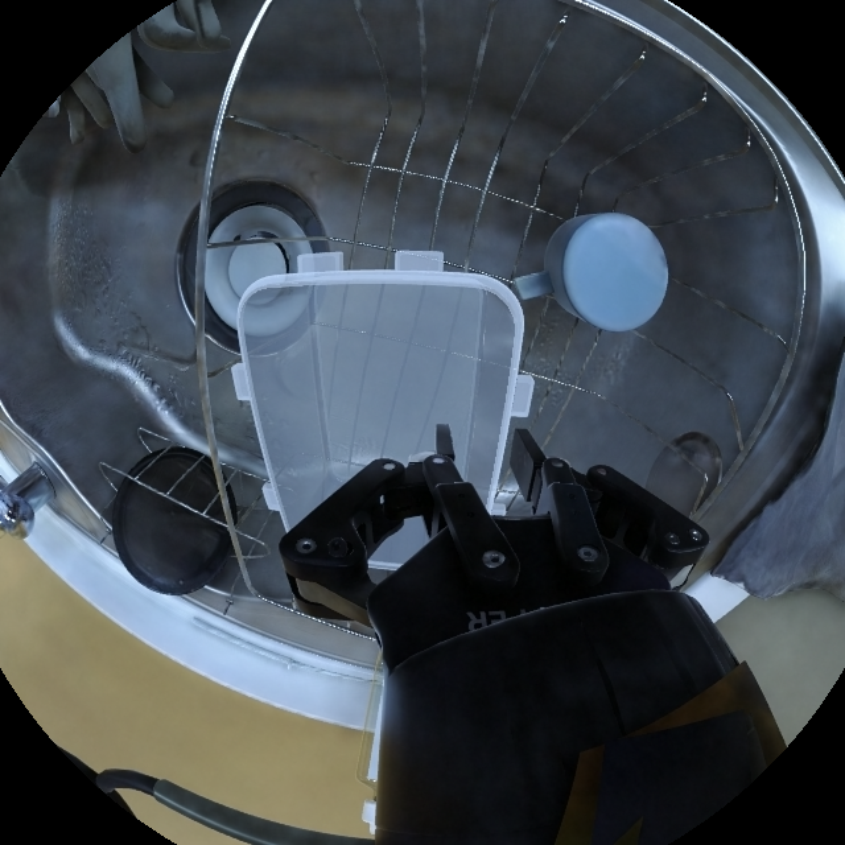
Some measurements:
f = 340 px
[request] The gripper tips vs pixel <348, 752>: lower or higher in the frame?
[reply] Higher
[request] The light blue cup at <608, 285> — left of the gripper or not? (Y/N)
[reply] N
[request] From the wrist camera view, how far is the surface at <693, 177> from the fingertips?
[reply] 21.6 centimeters
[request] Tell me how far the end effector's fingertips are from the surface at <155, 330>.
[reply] 40.4 centimeters
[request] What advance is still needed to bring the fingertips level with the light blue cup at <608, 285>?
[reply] 2.5 centimeters
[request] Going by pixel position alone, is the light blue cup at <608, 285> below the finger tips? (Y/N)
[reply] N
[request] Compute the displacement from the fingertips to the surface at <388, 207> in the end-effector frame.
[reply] Left by 5.9 centimeters; up by 14.9 centimeters; forward by 13.2 centimeters
